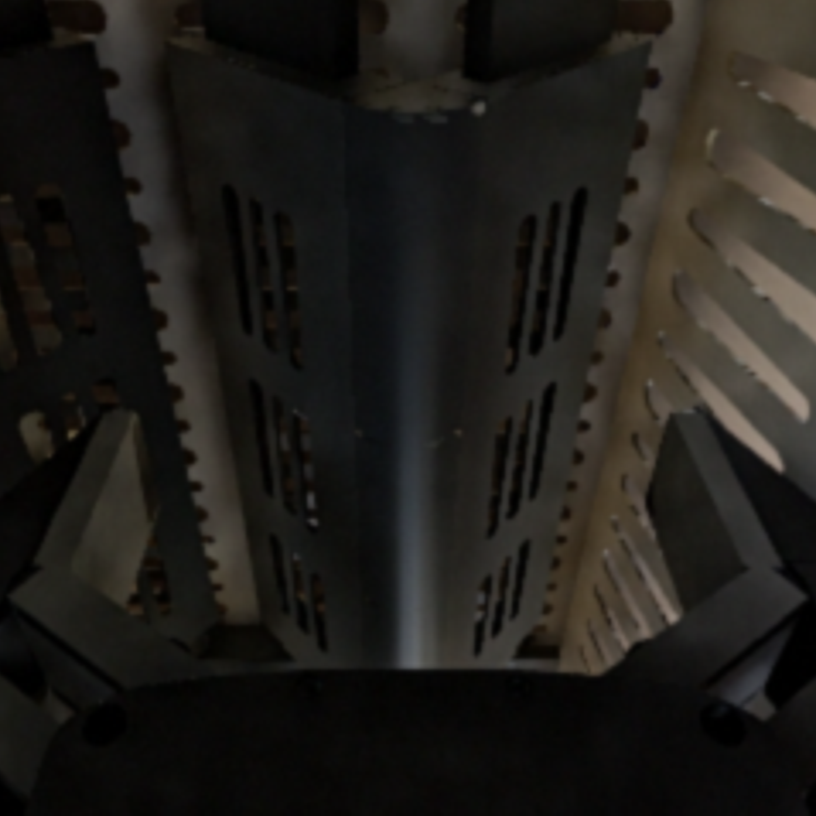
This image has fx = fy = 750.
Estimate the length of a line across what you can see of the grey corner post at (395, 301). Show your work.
Actual span ≈ 8.9 cm
Edge pixels: (208, 300), (600, 303)
Span in the image = √((600 - 208)² + (303 - 300)²) = 392 px
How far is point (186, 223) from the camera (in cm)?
17.7
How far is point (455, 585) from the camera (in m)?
0.183
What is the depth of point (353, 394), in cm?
14.6
